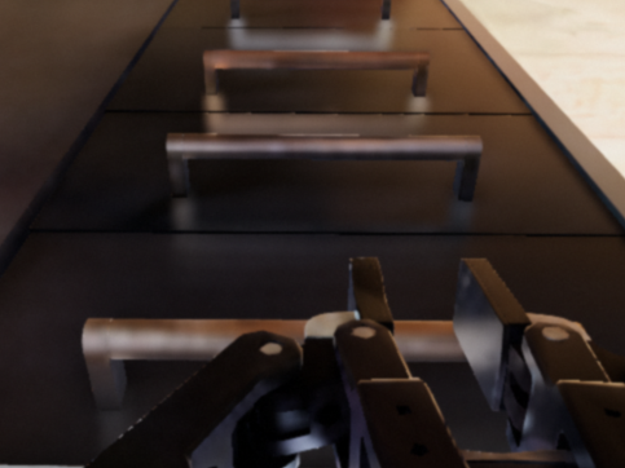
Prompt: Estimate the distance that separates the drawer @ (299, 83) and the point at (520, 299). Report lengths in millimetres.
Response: 290

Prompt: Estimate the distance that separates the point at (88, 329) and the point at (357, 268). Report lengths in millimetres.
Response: 103

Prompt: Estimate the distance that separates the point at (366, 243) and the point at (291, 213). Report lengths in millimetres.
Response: 47

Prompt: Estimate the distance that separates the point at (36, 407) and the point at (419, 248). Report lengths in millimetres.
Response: 189

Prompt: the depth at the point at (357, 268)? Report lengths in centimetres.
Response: 16.0

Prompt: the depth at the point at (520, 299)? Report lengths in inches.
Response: 11.3

